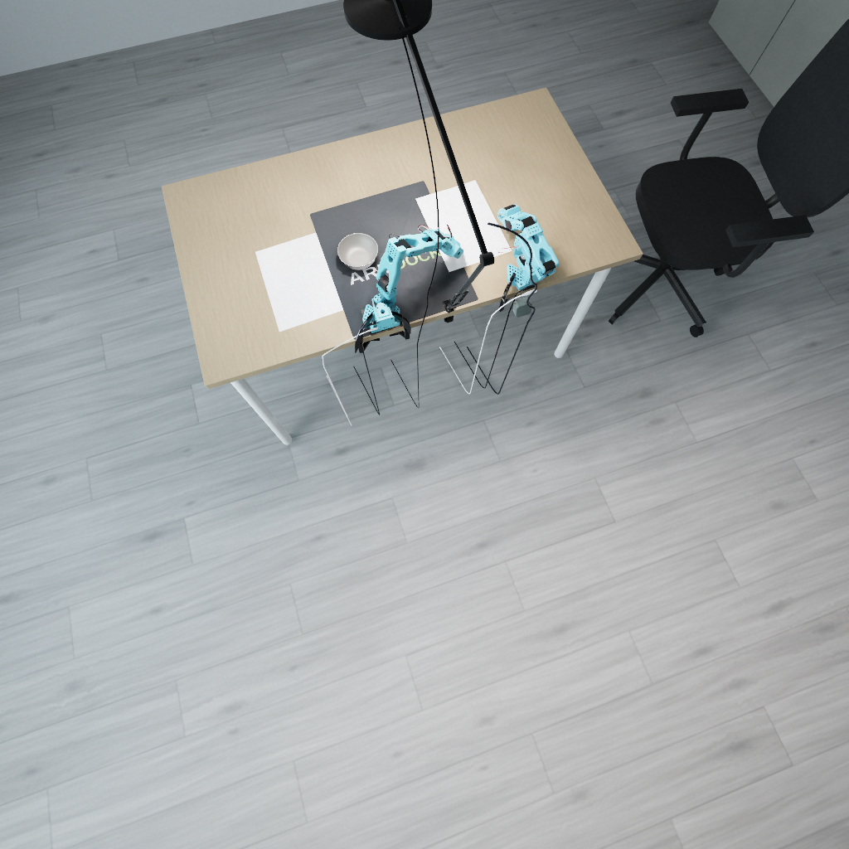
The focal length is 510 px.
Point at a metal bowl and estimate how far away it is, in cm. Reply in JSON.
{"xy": [357, 244], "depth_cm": 157.2}
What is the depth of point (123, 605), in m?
1.93
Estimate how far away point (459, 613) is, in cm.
192.0
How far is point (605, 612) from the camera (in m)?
1.92
